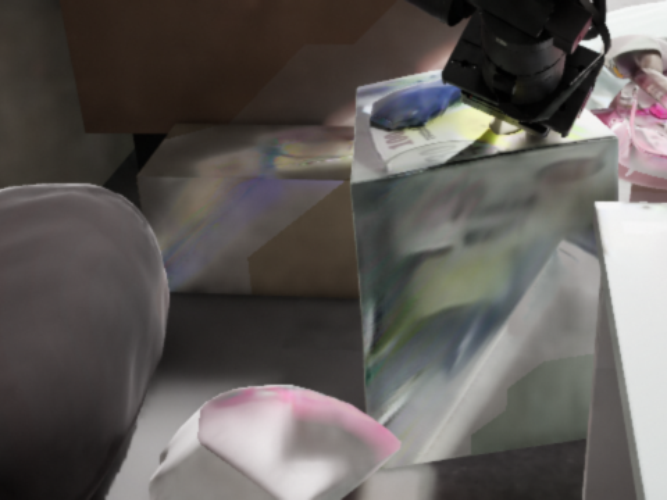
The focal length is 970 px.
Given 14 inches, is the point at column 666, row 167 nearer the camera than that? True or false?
False
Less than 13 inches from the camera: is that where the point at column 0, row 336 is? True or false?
False
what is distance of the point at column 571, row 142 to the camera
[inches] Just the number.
28.4
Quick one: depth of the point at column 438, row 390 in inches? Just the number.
31.7
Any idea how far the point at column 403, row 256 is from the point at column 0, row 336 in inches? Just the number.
12.3
